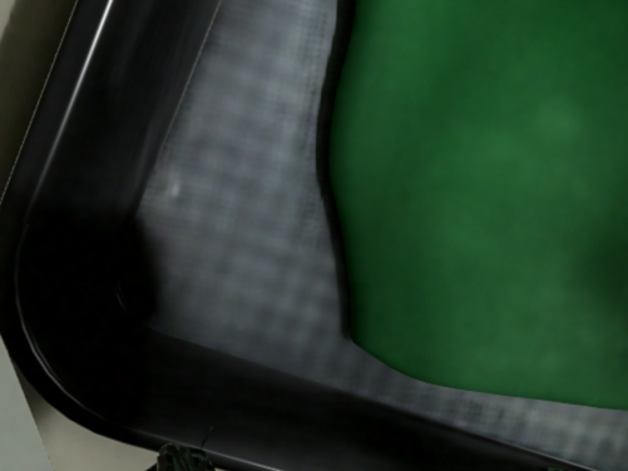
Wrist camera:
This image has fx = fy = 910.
Point (201,322) is at a depth of 168 mm.
From the viewpoint of this photo, point (614,194) is 173 mm away.
The distance between the lens and point (297,135) is 165 mm.
A straight line from point (594,300) to point (614,194) would be 21 mm long.
The actual distance between point (297,135) and point (474,137) is close to 32 mm.
A straight line from point (201,322) to point (193,259) would be 12 mm long.
